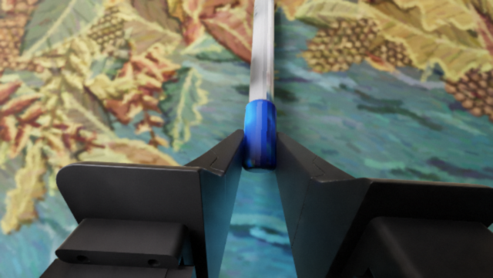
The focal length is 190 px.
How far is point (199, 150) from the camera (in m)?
0.138
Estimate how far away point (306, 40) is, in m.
0.146
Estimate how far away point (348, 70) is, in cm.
14.5
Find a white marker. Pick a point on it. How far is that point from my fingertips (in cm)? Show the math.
Where the fingertips would meet: pixel (256, 139), depth ≈ 11.1 cm
White marker: pixel (258, 69), depth ≈ 11.1 cm
Ahead = object depth - fingertip depth = 11.1 - 11.1 = 0.0 cm
Right of the fingertips ≈ 0.1 cm
Down from the fingertips ≈ -4.0 cm
Total distance = √(ahead² + right² + down²) = √(0.0² + 0.1² + (-4.0)²) = 4.0 cm
